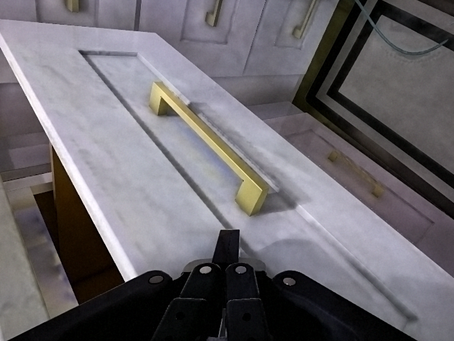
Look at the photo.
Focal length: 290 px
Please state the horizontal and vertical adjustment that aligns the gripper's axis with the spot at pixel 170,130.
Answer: 0.059 metres to the left, 0.052 metres up
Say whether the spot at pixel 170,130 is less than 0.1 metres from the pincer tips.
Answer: no
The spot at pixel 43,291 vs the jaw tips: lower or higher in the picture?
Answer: lower
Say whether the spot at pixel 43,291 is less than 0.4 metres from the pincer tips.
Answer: yes
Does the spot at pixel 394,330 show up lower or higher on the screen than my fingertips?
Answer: lower
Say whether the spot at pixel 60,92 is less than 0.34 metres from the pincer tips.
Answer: yes
